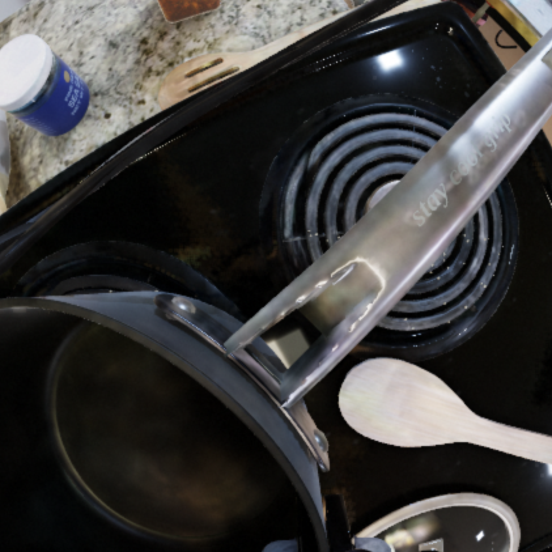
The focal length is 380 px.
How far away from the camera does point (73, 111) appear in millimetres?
283

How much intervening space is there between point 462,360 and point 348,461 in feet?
0.351

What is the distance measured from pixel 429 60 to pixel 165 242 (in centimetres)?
23.7

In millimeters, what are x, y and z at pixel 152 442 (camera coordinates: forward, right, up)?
(207, -74, -100)

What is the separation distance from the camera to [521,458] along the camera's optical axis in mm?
245

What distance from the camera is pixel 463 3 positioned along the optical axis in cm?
38.4

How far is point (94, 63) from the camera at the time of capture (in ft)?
0.994

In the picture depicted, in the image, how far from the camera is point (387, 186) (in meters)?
0.233

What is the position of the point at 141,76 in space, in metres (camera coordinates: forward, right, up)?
(0.302, -0.124, 0.179)

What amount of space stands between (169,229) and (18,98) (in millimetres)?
160

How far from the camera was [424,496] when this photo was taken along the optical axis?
0.808ft

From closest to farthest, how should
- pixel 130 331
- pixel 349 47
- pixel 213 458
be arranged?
pixel 130 331 → pixel 213 458 → pixel 349 47

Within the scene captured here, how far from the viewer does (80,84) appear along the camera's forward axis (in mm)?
280

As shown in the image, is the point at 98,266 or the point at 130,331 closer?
the point at 130,331

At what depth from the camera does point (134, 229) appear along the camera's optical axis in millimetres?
249

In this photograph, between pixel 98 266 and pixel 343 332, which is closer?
pixel 343 332

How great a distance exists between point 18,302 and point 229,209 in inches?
6.52
